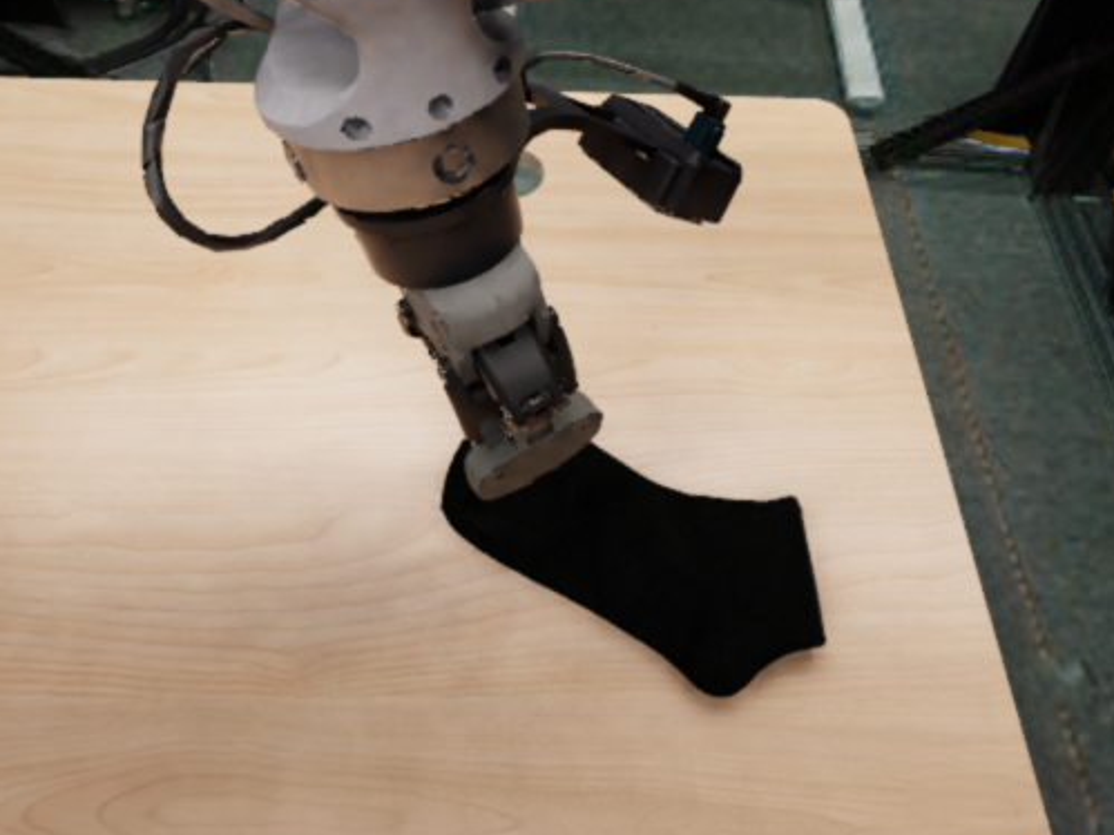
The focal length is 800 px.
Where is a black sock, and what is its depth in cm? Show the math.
Position in the image: (590, 525)
Edges: (442, 511), (821, 614)
Apparent span = √((821 − 442)² + (614 − 511)²) = 393 px
Physical span ≈ 18.9 cm
Distance from the camera = focal length × physical span ÷ apparent span = 800 × 18.9 ÷ 393 = 38.5 cm
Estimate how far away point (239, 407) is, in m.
0.438
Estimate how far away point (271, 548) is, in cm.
39.5
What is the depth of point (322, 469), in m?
0.419
